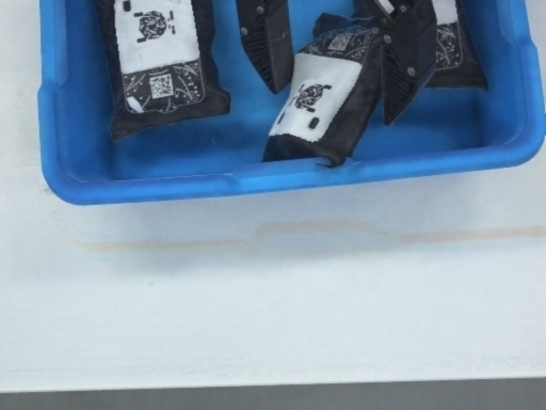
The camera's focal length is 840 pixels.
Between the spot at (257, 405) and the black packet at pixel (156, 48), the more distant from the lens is the spot at (257, 405).
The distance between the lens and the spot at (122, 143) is 61.6 centimeters.
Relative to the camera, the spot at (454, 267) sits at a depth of 58.8 centimeters.
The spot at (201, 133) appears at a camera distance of 61.5 centimeters.
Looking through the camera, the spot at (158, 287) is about 59.6 centimeters away.
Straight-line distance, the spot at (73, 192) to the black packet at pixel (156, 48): 12.0 centimeters.
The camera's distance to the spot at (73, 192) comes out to 53.1 centimeters.
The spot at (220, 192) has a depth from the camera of 52.9 centimeters.
